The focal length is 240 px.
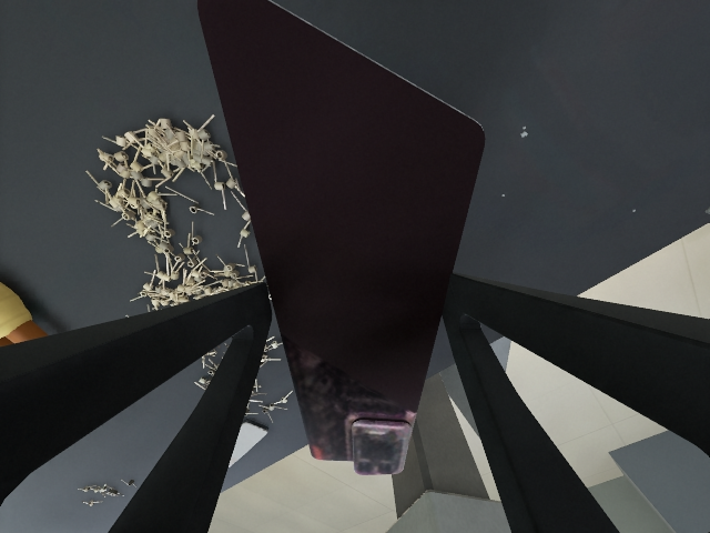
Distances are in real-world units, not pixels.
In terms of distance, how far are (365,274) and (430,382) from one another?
1.935 feet

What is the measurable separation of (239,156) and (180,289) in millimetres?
130

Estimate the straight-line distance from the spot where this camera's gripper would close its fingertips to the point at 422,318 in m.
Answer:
0.023

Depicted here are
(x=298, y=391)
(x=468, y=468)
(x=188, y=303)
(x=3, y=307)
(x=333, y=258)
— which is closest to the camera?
(x=188, y=303)

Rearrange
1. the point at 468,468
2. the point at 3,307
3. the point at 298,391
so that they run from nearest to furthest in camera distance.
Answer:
1. the point at 298,391
2. the point at 3,307
3. the point at 468,468

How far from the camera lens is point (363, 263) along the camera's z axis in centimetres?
7.2

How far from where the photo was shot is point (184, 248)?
0.476 feet

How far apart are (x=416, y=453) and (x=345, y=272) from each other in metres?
0.487

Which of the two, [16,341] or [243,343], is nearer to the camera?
[243,343]

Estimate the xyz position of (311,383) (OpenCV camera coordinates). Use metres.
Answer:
(-0.017, 0.046, 0.095)

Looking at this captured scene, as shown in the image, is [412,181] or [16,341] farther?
[16,341]

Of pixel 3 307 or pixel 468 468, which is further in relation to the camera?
pixel 468 468

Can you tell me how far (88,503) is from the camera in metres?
0.279

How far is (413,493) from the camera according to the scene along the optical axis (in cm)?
39.8

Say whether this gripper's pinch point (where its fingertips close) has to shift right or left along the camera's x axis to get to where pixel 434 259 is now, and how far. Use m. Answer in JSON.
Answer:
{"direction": "right", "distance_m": 0.023}

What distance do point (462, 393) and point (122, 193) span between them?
776 mm

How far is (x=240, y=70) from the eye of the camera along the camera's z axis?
51 millimetres

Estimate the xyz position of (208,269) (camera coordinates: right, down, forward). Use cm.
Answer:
(-9.3, 0.2, 15.3)

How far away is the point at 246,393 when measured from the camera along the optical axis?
0.065 metres

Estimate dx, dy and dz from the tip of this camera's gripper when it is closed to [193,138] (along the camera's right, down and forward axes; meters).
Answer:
(-0.079, -0.072, 0.038)

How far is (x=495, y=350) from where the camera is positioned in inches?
28.11

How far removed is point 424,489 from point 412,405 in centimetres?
40.8

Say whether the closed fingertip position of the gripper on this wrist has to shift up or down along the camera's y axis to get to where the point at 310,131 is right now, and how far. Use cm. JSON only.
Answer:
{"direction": "up", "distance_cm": 4.1}

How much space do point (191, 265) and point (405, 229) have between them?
141 mm

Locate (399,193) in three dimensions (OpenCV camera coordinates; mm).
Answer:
(12, -19, 63)

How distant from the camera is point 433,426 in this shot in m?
0.466

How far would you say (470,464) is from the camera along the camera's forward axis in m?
0.428
